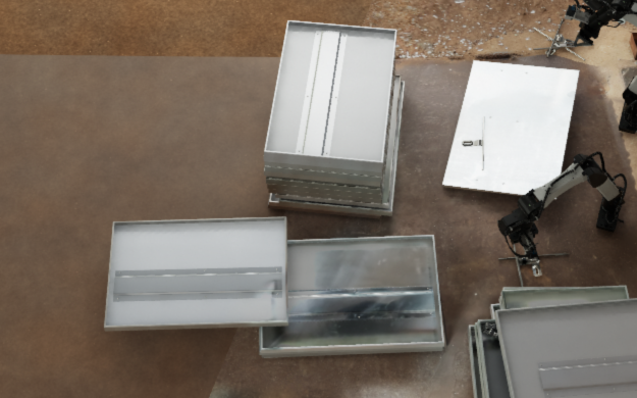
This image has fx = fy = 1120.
Query: So how far is the silver metal panel @ (x=539, y=142) from pixel (x=621, y=219)?
Result: Around 0.42m, point to point.
Query: So how far is pixel (x=274, y=228) from pixel (x=396, y=217)?
Result: Around 0.48m, point to point.
Query: So how far is pixel (x=109, y=122) from pixel (x=98, y=277)?
Result: Around 0.70m, point to point.
Query: So how far is pixel (x=253, y=369) from pixel (x=171, y=64)?
Result: Around 1.41m, point to point.
Query: What is the depth value of pixel (x=396, y=217)?
Result: Roughly 4.17m.
